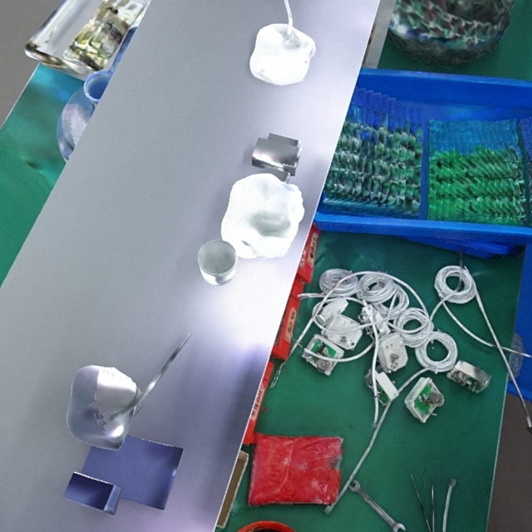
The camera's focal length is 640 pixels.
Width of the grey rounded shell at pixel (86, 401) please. 75 mm
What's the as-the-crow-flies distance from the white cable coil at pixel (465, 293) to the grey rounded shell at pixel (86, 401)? 879 mm
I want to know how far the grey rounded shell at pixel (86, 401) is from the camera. 650 mm
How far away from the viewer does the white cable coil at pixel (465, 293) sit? 1298 mm
